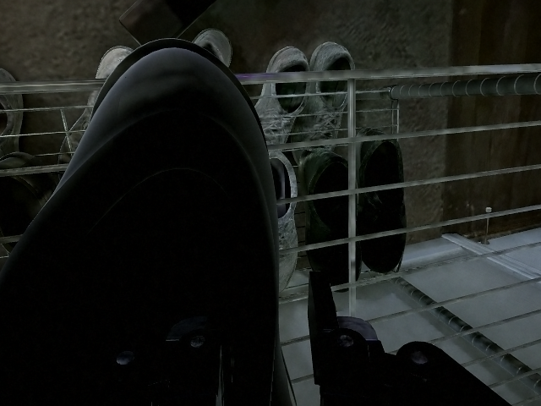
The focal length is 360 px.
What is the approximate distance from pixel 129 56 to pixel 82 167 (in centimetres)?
7.6

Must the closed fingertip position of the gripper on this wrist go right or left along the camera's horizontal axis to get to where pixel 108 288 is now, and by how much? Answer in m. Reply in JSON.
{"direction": "left", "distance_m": 0.063}

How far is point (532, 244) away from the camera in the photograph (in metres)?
0.259

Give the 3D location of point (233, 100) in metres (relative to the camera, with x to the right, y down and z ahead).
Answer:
(-0.010, -0.027, 0.093)

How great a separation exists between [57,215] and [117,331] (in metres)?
0.083

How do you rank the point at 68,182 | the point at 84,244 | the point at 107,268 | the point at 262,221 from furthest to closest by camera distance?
the point at 107,268 → the point at 84,244 → the point at 262,221 → the point at 68,182

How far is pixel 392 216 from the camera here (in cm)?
62.5

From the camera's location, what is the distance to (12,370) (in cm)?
10.6

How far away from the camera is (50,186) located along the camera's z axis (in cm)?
52.8

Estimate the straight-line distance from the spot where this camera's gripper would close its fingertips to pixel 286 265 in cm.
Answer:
48.9

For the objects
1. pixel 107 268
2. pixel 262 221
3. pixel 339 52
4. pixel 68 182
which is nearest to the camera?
pixel 68 182

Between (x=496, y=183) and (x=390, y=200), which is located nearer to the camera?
(x=390, y=200)

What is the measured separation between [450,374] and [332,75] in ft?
0.478

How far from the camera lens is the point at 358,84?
80.4 centimetres

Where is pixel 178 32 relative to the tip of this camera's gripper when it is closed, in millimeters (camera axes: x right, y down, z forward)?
(-158, -329, 471)

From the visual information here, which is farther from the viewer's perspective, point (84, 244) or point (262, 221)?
point (84, 244)

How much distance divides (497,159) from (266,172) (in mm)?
1082

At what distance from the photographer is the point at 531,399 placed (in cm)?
30.7

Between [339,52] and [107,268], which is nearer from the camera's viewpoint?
[107,268]

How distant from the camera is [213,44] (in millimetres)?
613

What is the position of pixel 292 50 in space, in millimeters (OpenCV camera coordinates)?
(42, -294, 688)

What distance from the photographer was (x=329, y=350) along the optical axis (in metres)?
0.096

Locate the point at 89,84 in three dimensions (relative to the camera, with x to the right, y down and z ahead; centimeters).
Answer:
(-7.8, -5.1, 15.6)

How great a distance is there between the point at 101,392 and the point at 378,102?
2.773 feet

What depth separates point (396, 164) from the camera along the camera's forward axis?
65.7cm

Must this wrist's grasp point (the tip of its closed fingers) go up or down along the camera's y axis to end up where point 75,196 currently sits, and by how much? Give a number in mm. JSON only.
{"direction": "up", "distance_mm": 38}

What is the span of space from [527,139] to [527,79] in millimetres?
715
